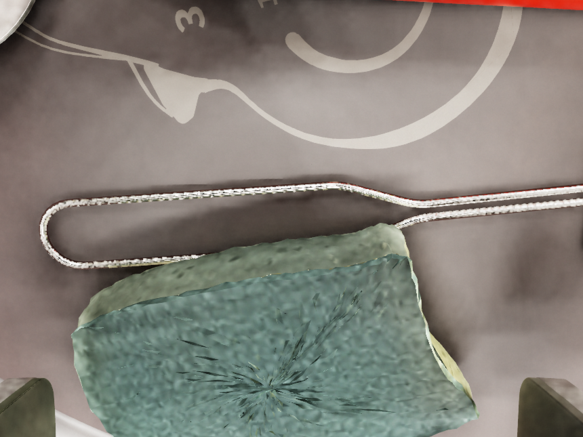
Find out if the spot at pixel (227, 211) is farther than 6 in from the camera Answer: Nope
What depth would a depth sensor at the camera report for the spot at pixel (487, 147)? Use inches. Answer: 4.0 in
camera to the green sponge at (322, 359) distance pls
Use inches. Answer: 3.9 in
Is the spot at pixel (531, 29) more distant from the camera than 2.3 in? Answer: Yep
